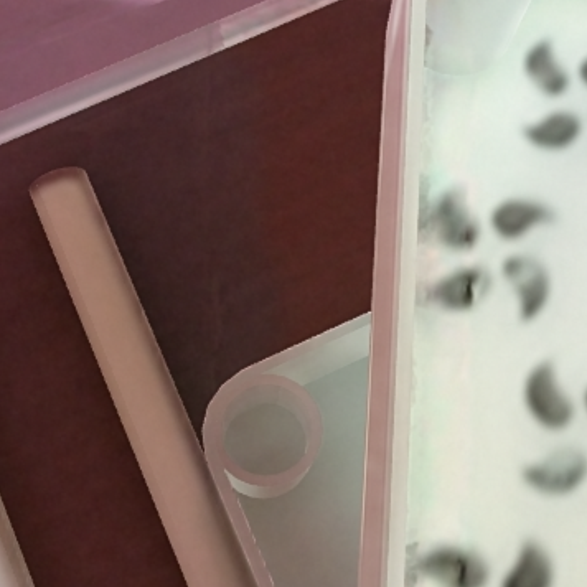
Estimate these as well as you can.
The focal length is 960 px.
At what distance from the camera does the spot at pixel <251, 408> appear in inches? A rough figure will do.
7 inches
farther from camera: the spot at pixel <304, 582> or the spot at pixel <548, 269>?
the spot at pixel <304, 582>
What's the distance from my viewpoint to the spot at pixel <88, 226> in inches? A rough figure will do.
10 inches
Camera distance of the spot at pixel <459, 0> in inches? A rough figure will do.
5 inches
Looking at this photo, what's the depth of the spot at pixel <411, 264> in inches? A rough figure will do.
4 inches
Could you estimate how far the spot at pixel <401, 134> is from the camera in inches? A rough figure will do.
4 inches
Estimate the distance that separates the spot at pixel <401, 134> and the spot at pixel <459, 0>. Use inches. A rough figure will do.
1 inch
